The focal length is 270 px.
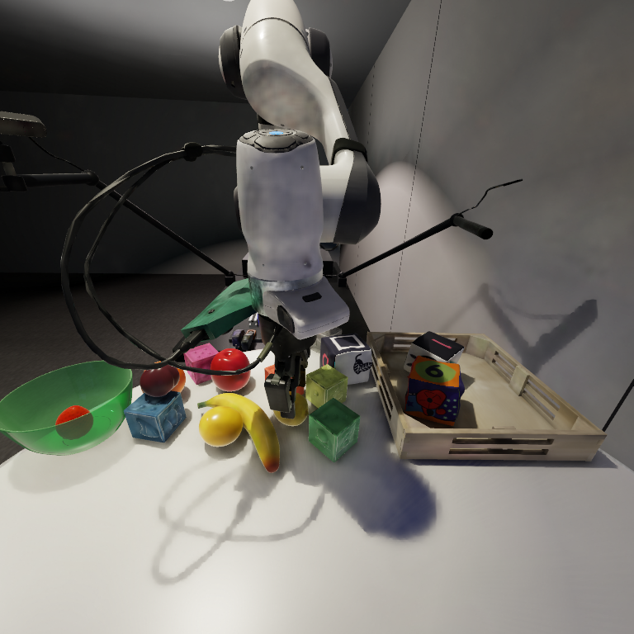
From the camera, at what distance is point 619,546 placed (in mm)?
298

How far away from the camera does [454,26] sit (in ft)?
4.36

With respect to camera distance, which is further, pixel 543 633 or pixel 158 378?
pixel 158 378

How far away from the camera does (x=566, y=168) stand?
77.3 centimetres

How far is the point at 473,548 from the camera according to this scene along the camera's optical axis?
0.29m

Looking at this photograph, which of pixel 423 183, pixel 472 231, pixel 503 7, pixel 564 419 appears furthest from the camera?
pixel 423 183

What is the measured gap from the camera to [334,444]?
36.7 cm

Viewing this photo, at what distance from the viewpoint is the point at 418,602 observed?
0.830ft

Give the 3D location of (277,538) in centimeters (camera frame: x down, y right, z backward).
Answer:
(24.3, -4.3, -29.7)

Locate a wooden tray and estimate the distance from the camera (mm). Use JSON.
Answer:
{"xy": [498, 412], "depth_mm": 476}

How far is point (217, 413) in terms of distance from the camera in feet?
1.28

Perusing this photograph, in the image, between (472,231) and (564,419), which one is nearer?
(564,419)

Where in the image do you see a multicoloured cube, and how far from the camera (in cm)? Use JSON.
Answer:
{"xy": [440, 387], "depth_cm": 42.0}

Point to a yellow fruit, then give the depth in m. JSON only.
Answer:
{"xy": [221, 421], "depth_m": 0.383}

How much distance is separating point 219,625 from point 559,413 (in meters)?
0.53

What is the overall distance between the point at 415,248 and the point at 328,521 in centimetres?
173.5

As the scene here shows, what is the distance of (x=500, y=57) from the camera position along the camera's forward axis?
3.364 feet

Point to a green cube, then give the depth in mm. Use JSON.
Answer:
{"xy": [333, 432], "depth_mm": 364}

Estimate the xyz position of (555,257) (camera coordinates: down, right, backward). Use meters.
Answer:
(-0.175, 0.710, -0.806)

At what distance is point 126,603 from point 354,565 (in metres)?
0.21

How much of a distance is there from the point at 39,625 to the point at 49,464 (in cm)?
19.6
